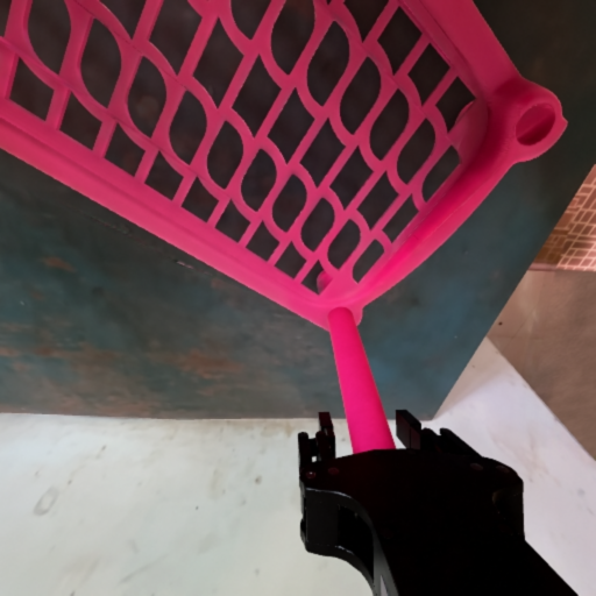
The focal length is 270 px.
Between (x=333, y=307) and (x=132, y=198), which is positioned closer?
(x=132, y=198)

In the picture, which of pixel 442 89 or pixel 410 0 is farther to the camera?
pixel 442 89

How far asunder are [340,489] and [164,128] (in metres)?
0.24

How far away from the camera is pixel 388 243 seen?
239 millimetres

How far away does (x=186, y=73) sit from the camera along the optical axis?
177 mm

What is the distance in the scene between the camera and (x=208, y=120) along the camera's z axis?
190mm

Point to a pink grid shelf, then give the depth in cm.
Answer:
[512,114], 18.2 cm

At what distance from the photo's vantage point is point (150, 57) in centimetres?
17.2

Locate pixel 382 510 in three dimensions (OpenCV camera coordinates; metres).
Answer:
(0.028, 0.071, 0.090)

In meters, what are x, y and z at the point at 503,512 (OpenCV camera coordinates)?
(0.077, 0.080, 0.100)

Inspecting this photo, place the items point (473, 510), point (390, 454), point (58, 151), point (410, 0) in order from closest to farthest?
point (473, 510)
point (390, 454)
point (410, 0)
point (58, 151)

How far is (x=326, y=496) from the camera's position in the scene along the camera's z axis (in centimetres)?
9.9

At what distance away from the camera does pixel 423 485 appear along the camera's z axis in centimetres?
10.1

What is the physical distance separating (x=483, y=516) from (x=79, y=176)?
297 mm

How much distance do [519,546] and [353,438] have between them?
9.4 cm

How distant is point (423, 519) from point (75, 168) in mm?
285

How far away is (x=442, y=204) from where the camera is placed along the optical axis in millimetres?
221

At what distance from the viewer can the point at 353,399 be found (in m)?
0.18

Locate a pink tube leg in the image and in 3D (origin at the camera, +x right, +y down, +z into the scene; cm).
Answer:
(347,343), at (4.1, 3.8, 22.0)
